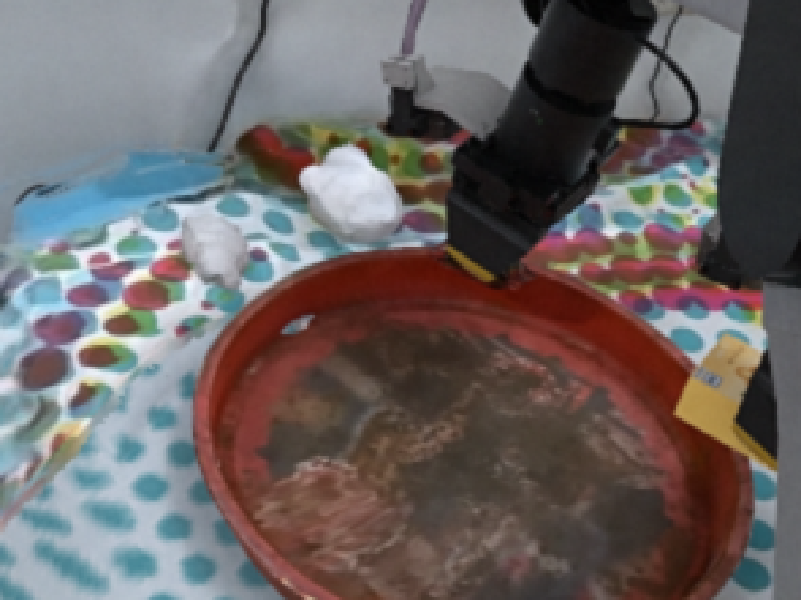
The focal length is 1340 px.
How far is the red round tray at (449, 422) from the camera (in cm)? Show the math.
Physical span ≈ 32.6 cm
Opposite edges: (193, 427), (754, 505)
Apparent span = √((754 − 193)² + (505 − 427)²) = 566 px
Distance = focal length × physical span / apparent span = 1340 × 32.6 / 566 = 77.2 cm
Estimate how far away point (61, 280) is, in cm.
86.8
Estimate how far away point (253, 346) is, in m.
0.86
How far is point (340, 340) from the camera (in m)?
0.89
